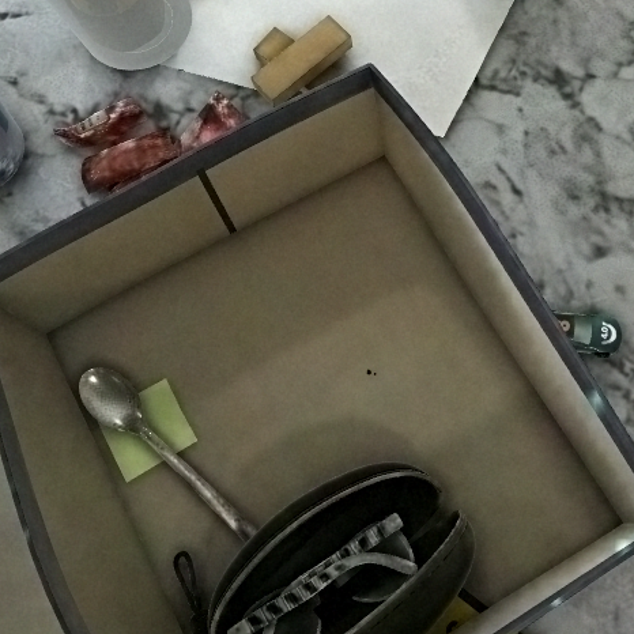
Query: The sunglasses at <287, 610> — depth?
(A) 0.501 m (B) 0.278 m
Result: A
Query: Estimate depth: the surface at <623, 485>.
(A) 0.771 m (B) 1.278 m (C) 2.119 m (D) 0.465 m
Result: D
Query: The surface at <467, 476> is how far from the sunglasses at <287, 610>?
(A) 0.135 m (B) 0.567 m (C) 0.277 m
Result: A
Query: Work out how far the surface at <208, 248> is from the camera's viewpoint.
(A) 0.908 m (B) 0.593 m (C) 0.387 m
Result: B
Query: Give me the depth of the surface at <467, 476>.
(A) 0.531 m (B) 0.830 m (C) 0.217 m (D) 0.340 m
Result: A
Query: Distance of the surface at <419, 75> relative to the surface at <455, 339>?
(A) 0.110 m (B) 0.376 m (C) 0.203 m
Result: C
